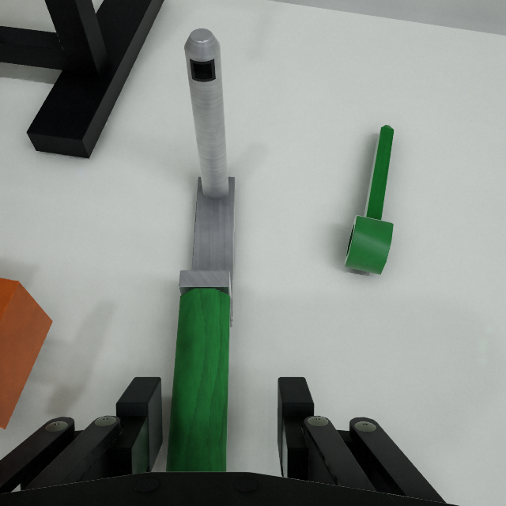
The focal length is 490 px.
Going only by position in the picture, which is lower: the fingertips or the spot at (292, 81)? the fingertips
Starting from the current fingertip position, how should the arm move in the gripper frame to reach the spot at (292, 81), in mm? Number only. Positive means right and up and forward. (+30, +118, +138)
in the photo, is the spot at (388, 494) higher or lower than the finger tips lower
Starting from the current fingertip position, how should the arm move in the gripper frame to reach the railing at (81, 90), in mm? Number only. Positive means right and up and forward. (-72, +108, +112)
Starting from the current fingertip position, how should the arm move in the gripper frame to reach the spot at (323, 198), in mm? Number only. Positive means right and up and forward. (+40, +57, +90)
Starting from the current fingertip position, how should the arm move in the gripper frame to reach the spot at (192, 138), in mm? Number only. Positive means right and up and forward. (-20, +85, +112)
